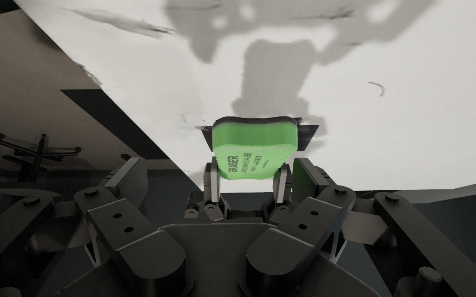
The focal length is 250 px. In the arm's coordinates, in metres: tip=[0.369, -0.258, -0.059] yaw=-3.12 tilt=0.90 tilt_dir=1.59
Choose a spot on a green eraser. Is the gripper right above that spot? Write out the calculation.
Green eraser: pixel (267, 151)
Where the gripper would land: (221, 150)
Offset right in the picture ≈ 0.030 m
Offset up in the picture ≈ -0.006 m
Picture right, in the arm's axes = (cos(yaw), sin(yaw)) = (cos(-3.12), sin(-3.12)) = (-1.000, -0.022)
Picture up, in the arm's axes = (-sin(yaw), cos(yaw)) = (0.022, -1.000)
Move = offset right × picture right + offset up × picture up = 0.030 × (-1.000, -0.022) + (-0.006) × (0.022, -1.000) = (-0.030, 0.005) m
Target = tip + move = (0.369, -0.258) + (-0.030, 0.005) = (0.339, -0.253) m
Length of the move = √((-0.030)² + 0.005²) = 0.030 m
Lined up (within 0.02 m)? 0.030 ≥ 0.02, so no
